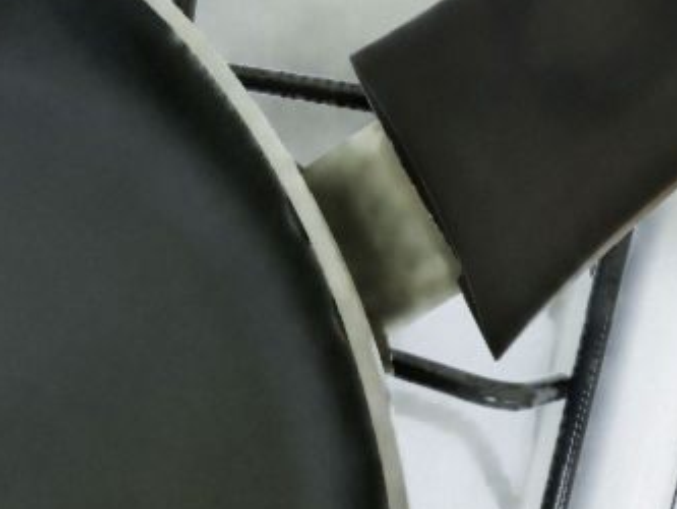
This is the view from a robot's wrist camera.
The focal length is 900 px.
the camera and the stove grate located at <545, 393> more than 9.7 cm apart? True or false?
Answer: true
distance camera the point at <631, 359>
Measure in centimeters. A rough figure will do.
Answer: The point at <631, 359> lies at roughly 21 cm from the camera.
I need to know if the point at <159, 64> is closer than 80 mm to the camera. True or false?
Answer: false
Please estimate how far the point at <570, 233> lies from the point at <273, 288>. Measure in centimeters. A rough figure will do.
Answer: From the point at <570, 233> to the point at <273, 288> it is 9 cm.
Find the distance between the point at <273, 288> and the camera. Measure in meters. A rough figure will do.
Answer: Along the camera's viewing axis, the point at <273, 288> is 0.19 m out.
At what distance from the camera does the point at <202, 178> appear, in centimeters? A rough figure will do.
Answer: Seen from the camera, the point at <202, 178> lies at a depth of 20 cm.
